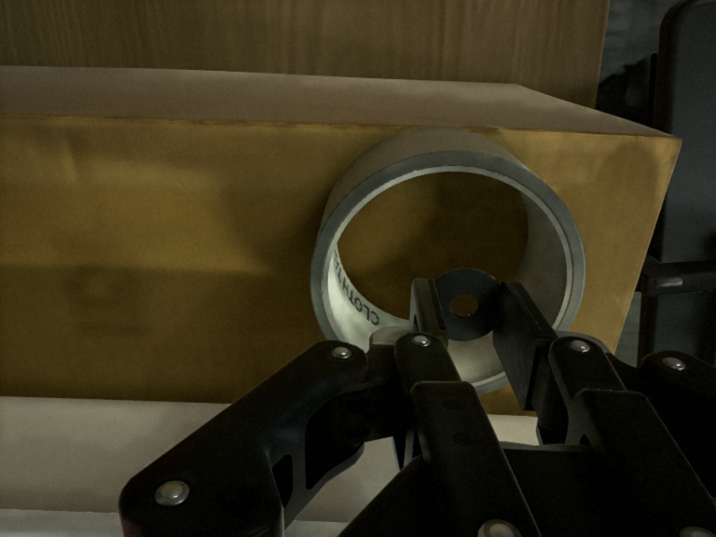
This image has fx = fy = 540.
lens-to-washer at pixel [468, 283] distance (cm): 16.4
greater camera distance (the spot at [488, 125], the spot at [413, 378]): spot at [488, 125]
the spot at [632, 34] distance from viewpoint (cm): 105.9
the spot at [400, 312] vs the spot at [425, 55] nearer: spot at [400, 312]
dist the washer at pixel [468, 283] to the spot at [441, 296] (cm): 0.9
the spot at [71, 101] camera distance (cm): 22.8
